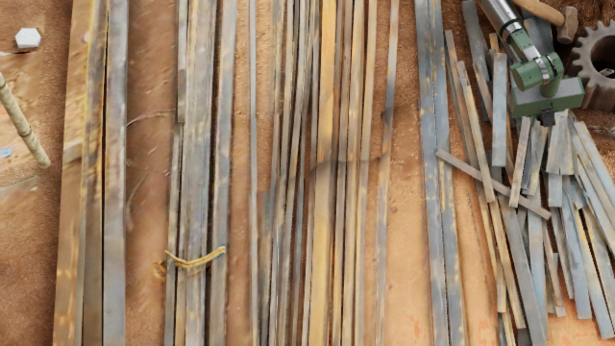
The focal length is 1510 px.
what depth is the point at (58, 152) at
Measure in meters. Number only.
3.53
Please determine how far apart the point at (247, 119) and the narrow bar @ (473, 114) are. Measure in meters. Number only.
0.54
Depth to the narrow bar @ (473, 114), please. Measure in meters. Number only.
3.60
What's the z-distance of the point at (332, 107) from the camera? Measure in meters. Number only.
3.59
